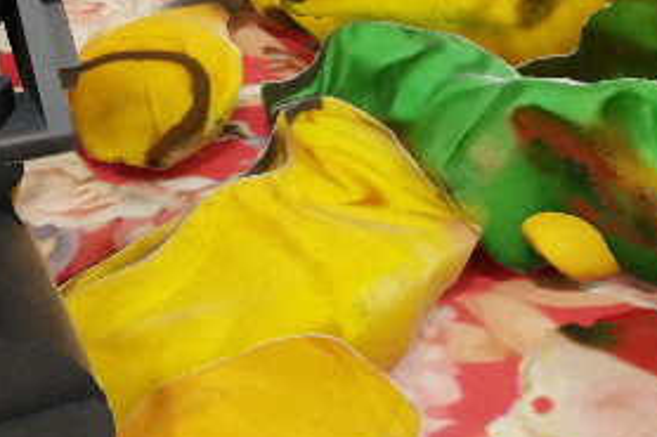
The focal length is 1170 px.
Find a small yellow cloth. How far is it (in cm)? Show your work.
Pixel: (145, 86)
Opposite edges: (73, 124), (239, 52)
Size in the image = √((239 - 73)² + (124 - 52)²) = 181 px
Physical size ≈ 10.3 cm
Depth = focal length · physical size / size in the image = 1170 · 10.3 / 181 = 66.6 cm
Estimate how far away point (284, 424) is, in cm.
42.8
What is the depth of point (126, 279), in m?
0.53
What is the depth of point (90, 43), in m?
0.70
